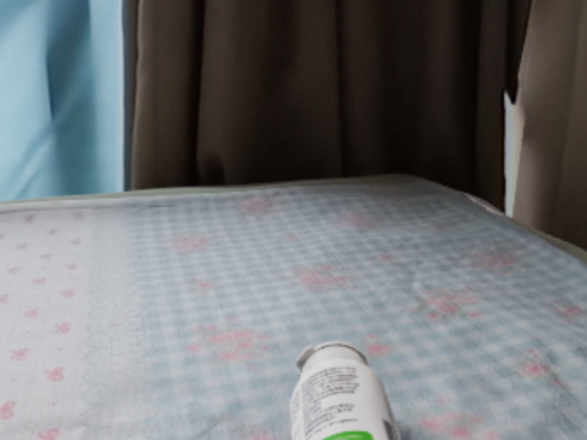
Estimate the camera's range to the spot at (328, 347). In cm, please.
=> The distance between the lens and the spot at (328, 347) is 31.3 centimetres.
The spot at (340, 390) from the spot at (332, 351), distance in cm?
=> A string stretched from the spot at (340, 390) to the spot at (332, 351) would measure 4.3 centimetres.
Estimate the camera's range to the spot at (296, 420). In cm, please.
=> From the viewpoint of this photo, the spot at (296, 420) is 26.9 centimetres away.
